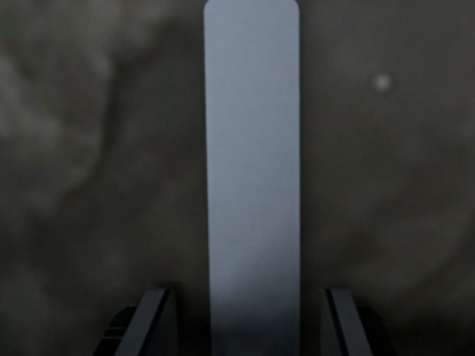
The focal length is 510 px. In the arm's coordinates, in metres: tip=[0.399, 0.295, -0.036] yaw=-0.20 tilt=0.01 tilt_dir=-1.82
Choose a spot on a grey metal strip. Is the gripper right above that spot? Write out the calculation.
Grey metal strip: pixel (250, 341)
Going straight down, the gripper lands at: (248, 315)
Gap right in the picture ≈ 0.001 m
Gap up in the picture ≈ -0.009 m
Picture right, in the arm's axes = (cos(yaw), sin(yaw)) = (cos(-0.20), sin(-0.20)) = (0.980, -0.199)
Picture up, in the arm's axes = (-sin(yaw), cos(yaw)) = (0.199, 0.980)
Move = gap right × picture right + gap up × picture up = 0.001 × (0.980, -0.199) + (-0.009) × (0.199, 0.980) = (-0.001, -0.009) m
Goal = tip + move = (0.399, 0.295) + (-0.001, -0.009) = (0.398, 0.286) m
Distance to move = √((-0.001)² + (-0.009)²) = 0.009 m
Lined up (within 0.02 m)? 0.009 < 0.02, so yes
